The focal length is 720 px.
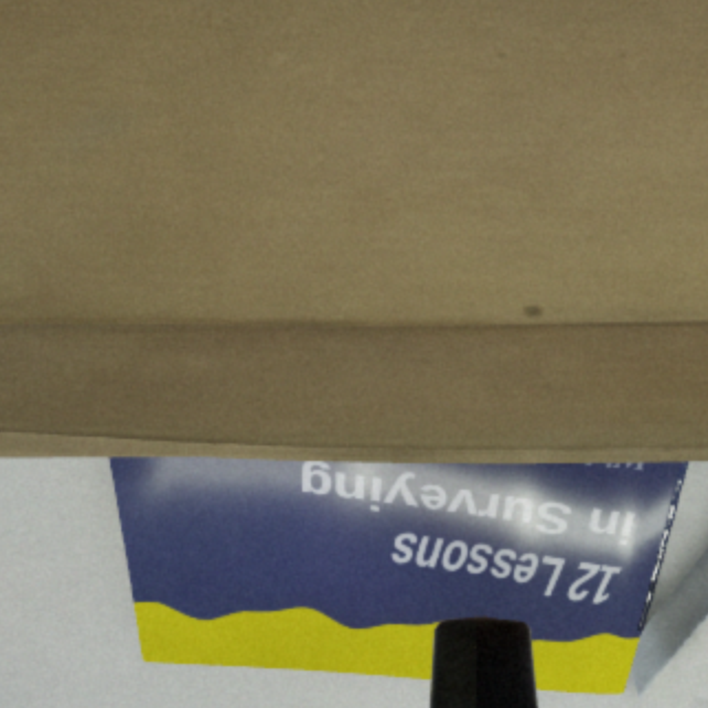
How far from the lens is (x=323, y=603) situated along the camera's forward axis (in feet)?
0.847

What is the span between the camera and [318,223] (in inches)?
4.95

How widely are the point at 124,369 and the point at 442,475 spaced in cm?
14.9

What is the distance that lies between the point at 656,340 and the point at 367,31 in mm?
93

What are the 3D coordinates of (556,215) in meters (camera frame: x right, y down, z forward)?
(0.035, -0.023, 0.121)

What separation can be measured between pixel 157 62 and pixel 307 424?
0.339 ft

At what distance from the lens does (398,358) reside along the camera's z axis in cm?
9.9

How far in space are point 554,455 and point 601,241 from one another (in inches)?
2.22

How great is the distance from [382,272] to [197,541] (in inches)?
6.59

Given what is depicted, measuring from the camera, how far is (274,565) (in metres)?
0.254

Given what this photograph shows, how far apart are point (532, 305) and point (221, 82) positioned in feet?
0.258

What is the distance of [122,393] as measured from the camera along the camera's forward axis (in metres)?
0.090

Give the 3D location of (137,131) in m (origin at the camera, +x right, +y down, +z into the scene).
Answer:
(-0.037, -0.039, 0.145)

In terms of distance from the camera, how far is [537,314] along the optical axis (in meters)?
0.109

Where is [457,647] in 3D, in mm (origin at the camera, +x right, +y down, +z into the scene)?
(14, 38, 89)

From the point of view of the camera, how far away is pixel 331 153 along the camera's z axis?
0.136 meters

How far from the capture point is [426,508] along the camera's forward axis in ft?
0.774

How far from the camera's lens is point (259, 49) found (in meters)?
0.156
